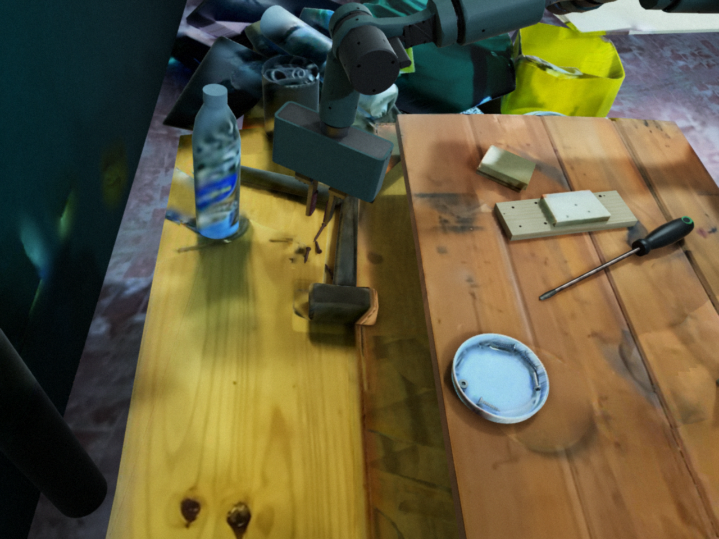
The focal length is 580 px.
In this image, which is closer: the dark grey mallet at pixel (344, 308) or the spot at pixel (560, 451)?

spot at pixel (560, 451)

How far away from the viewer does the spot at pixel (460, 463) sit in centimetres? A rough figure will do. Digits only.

54

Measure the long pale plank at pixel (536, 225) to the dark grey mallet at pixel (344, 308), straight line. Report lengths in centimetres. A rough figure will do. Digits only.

27

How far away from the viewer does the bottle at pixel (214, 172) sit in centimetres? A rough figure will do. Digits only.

78

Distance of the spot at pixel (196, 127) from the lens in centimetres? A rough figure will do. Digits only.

75

